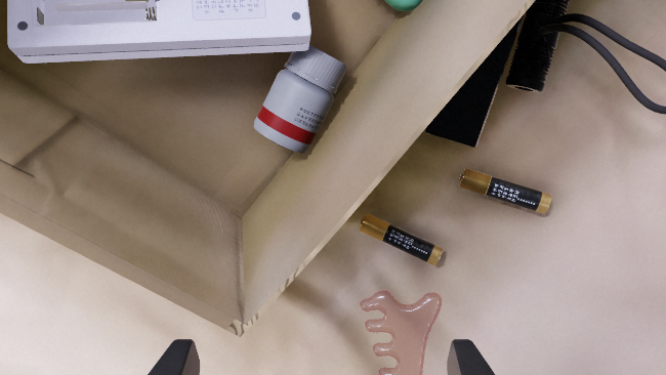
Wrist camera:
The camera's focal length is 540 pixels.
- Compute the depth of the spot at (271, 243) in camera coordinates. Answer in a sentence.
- The spot at (271, 243) appears at a camera distance of 243 mm.
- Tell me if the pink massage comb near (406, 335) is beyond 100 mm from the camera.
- yes
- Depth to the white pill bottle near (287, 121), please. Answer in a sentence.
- Relative to the camera, the white pill bottle near (287, 121) sits at a depth of 254 mm.
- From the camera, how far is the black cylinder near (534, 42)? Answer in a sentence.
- The range from the camera to the black cylinder near (534, 42) is 252 mm.
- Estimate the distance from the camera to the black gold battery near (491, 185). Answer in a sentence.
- Along the camera's viewing axis, the black gold battery near (491, 185) is 268 mm out.
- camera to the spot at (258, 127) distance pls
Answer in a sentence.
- The spot at (258, 127) is at a depth of 260 mm.
